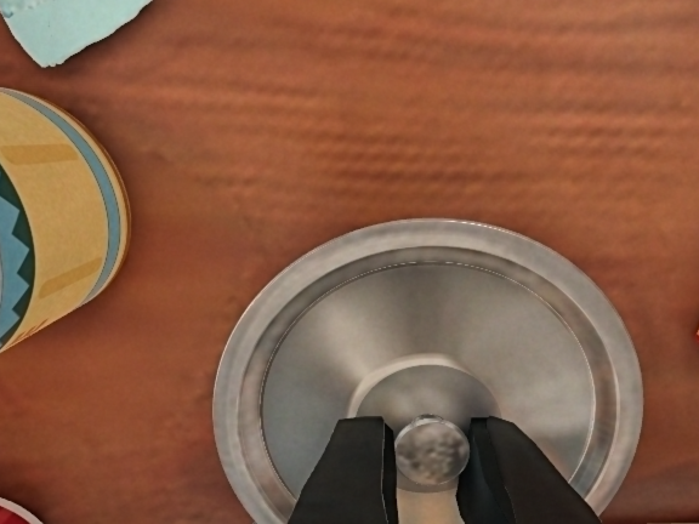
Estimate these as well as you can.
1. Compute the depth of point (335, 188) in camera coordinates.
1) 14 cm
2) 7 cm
1
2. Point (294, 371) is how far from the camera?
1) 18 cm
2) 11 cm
2
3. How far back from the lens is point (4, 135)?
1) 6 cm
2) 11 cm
2
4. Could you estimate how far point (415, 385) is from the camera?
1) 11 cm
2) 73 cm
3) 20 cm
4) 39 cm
1
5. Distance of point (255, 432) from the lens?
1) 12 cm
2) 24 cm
1
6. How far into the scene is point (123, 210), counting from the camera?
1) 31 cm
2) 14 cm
2
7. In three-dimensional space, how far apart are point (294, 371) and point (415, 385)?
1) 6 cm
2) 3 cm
2
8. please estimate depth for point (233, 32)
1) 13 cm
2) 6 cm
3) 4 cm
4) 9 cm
1
